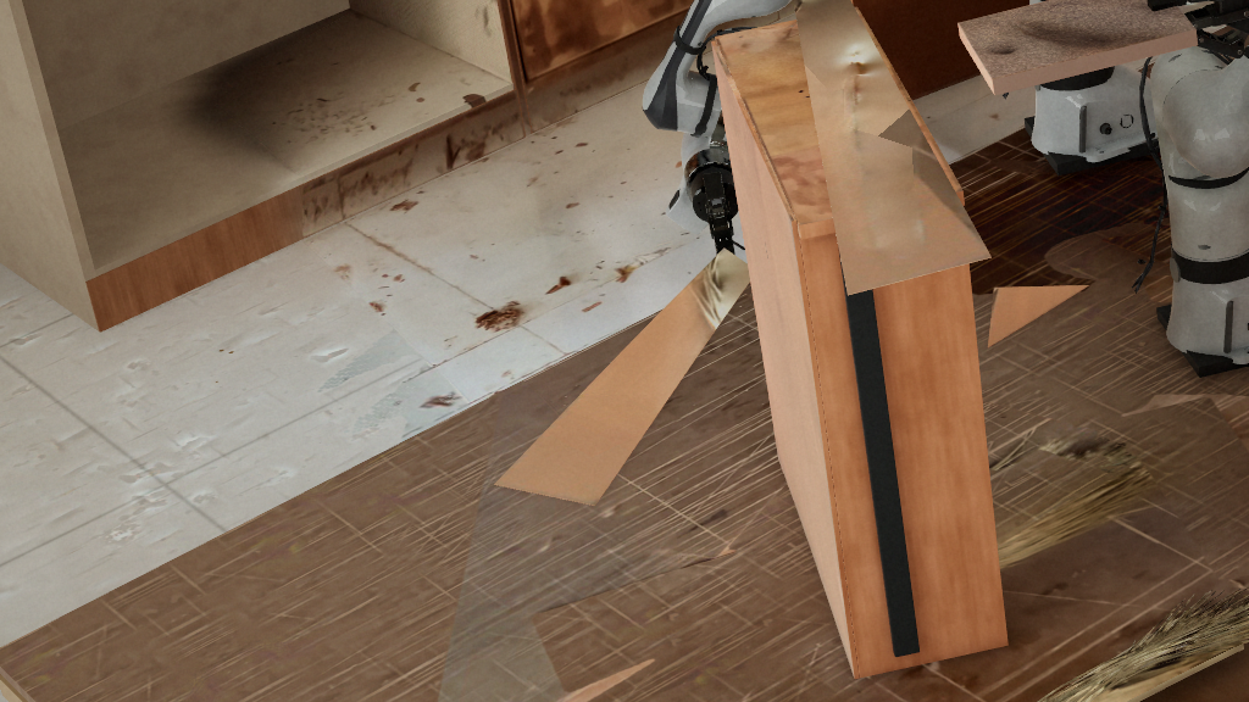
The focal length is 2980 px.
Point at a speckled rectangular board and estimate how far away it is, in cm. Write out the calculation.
Location: (1020, 34)
Edges: (973, 59), (1180, 8)
Span in the image = √((1180 − 973)² + (59 − 8)²) = 213 px
Physical span ≈ 22.9 cm
Depth = focal length × physical span / span in the image = 2980 × 22.9 / 213 = 320.4 cm
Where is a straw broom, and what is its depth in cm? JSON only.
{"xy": [1189, 636], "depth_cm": 338.1}
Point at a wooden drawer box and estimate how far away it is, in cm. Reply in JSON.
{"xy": [878, 374], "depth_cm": 327.5}
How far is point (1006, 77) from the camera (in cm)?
314.3
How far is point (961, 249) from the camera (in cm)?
306.7
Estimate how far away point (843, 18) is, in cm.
361.3
